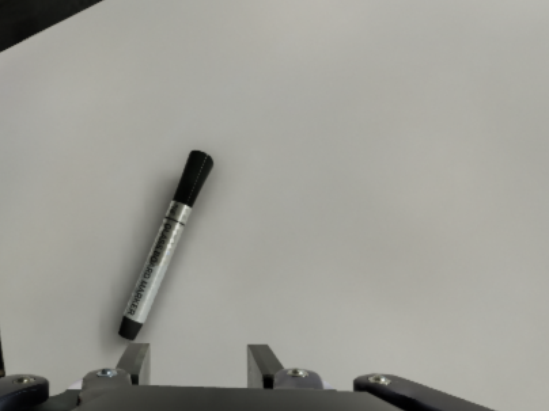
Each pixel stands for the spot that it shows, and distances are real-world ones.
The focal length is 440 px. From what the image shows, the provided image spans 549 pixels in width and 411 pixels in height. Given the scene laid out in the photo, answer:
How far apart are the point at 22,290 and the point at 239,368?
0.17 metres

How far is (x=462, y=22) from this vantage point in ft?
1.13

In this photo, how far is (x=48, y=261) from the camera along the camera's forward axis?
1.032ft

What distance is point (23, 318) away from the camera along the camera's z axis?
303 millimetres

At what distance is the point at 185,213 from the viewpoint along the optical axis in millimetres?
301

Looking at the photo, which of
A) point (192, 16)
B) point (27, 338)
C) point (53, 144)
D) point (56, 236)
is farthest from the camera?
point (192, 16)

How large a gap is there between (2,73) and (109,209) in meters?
0.20

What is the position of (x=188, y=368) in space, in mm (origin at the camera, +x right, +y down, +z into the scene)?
(-58, 105, 285)

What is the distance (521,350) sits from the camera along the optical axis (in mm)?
277

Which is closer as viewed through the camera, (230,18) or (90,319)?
(90,319)

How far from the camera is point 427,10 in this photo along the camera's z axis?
13.81 inches

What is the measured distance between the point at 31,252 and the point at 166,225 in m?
0.12

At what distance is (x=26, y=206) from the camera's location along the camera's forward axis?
330 millimetres

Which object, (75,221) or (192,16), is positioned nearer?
(75,221)

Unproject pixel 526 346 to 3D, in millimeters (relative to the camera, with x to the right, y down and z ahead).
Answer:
(133, 76, 278)

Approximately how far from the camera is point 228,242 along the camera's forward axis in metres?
0.31

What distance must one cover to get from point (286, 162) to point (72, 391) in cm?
23.6

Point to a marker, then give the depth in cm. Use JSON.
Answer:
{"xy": [166, 242], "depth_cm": 29.3}
